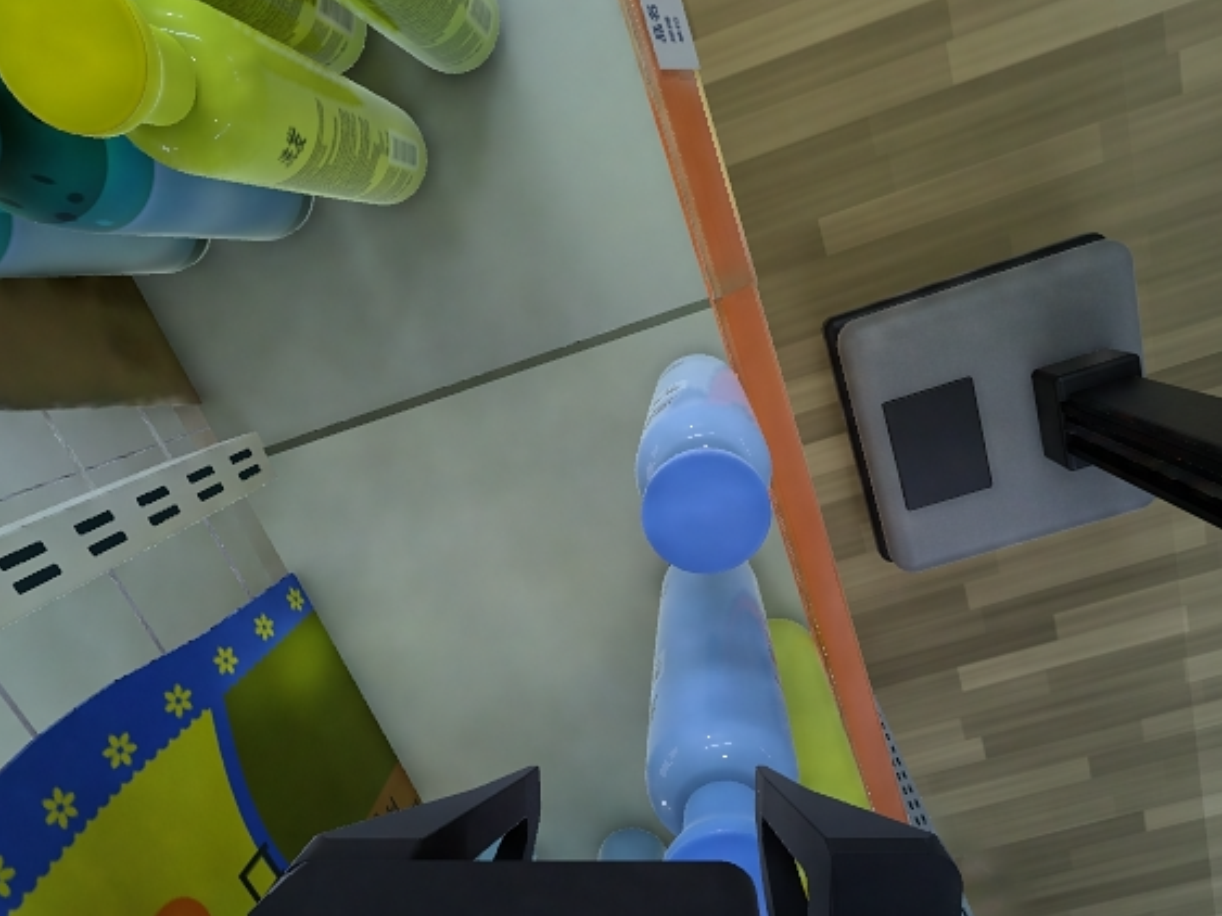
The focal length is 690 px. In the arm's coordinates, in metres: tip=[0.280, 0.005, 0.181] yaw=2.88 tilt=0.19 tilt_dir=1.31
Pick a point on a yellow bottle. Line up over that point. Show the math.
Yellow bottle: at (274, 100)
Spot straight below the gripper: (667, 493)
Gap right in the picture ≈ -0.123 m
Gap up in the picture ≈ 0.180 m
Picture right, in the arm's axes = (cos(yaw), sin(yaw)) = (cos(2.88), sin(2.88)) = (-0.966, 0.259)
Picture up, in the arm's axes = (-sin(yaw), cos(yaw)) = (-0.259, -0.966)
Move = gap right * picture right + gap up * picture up = -0.123 * (-0.966, 0.259) + 0.180 * (-0.259, -0.966) = (0.072, -0.206) m
Target = tip + move = (0.280, 0.005) + (0.072, -0.206) = (0.352, -0.201) m
Distance to move = sqrt(0.072^2 + (-0.206)^2) = 0.218 m
Already lined up (within 0.02 m)? 0.218 >= 0.02, so no
